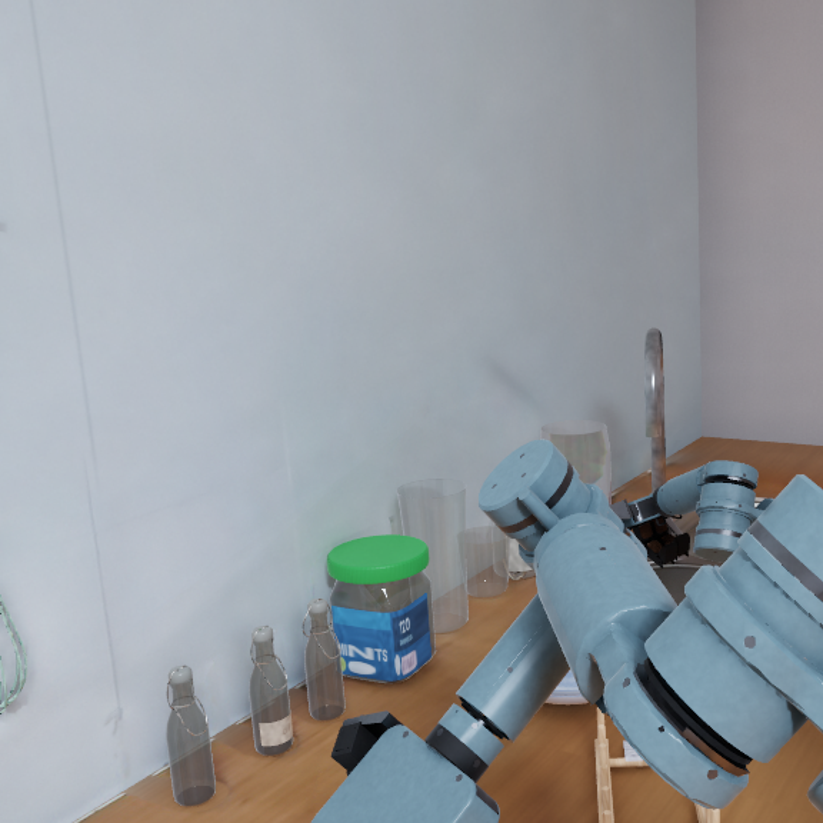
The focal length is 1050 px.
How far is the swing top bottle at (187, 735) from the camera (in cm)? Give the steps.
Real size ≈ 15.6 cm
Endpoints: (179, 665), (196, 805)
Size in pixels = √((196 − 179)² + (805 − 665)²) = 141 px
Depth = focal length × real size / size in pixels = 1050 × 15.6 / 141 = 116.2 cm
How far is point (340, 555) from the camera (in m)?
1.432
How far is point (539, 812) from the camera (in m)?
1.110
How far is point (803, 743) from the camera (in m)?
1.220
